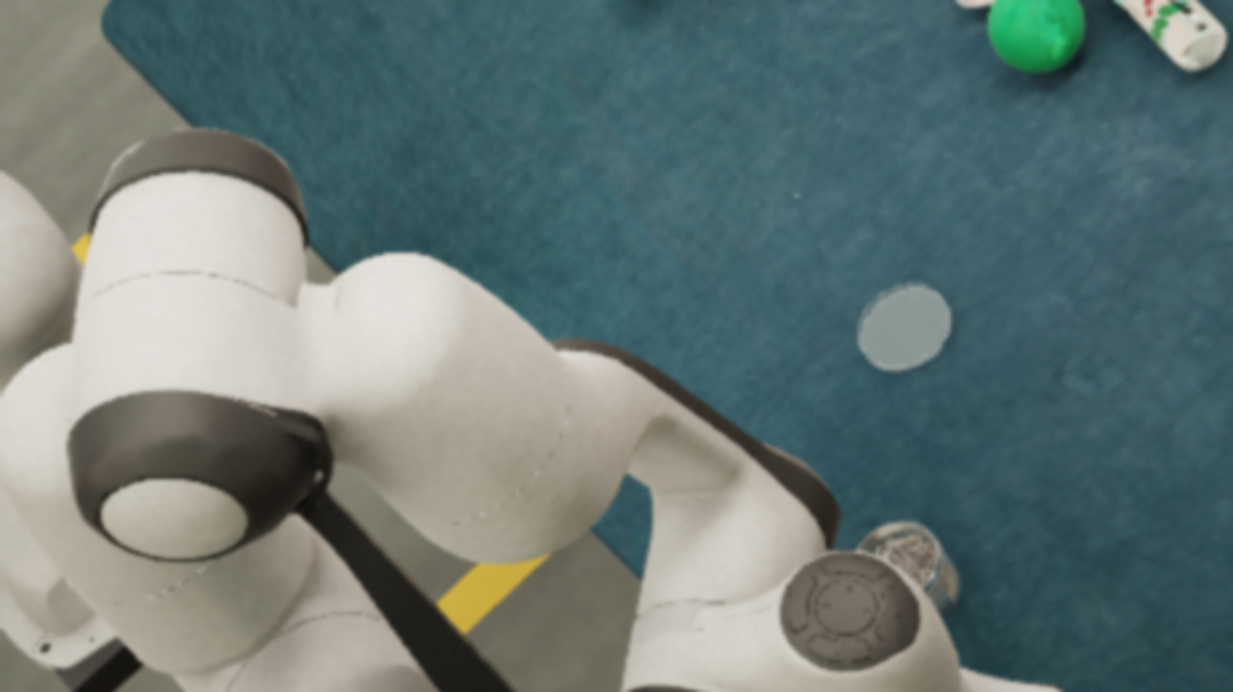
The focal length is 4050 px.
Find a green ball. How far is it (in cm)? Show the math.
Pixel: (1031, 41)
Edge pixels: (988, 23), (1083, 23)
Size in pixels = 1083 - 988 = 95 px
True size ≈ 6.2 cm
Distance from the camera = focal length · true size / size in pixels = 4050 · 6.2 / 95 = 264.3 cm
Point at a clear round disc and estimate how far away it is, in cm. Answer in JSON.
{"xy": [890, 318], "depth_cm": 261.9}
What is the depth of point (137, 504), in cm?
184.6
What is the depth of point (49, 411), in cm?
195.4
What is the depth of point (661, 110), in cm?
280.3
